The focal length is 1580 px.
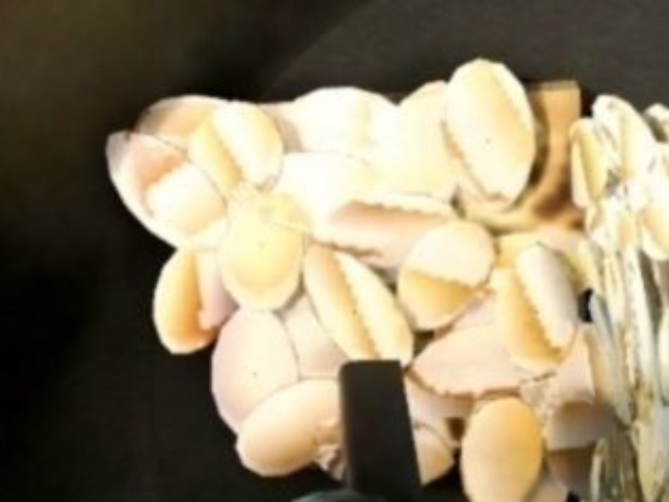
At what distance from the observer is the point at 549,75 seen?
199 mm

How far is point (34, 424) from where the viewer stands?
0.21 metres

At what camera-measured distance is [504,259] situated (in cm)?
20.1

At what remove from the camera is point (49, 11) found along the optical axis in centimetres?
17.8

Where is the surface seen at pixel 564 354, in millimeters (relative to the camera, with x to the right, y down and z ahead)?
(29, 13, 202)

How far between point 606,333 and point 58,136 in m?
0.07

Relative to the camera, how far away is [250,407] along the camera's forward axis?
0.691 ft

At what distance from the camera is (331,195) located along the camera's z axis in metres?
0.20

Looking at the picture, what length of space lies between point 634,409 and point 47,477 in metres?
0.08

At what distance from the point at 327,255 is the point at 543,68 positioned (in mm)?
36

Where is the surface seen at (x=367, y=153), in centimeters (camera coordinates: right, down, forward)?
(0.4, -1.2, 19.8)

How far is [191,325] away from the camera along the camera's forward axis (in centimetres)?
20.8

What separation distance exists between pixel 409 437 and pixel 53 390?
3.26 inches

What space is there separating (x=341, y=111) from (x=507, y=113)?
0.02 metres

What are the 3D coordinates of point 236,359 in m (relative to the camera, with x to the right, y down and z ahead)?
(-0.013, 0.014, 0.208)

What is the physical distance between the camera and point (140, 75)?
19.6 cm

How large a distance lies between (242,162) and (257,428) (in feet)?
0.12

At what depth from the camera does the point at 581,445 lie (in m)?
0.21
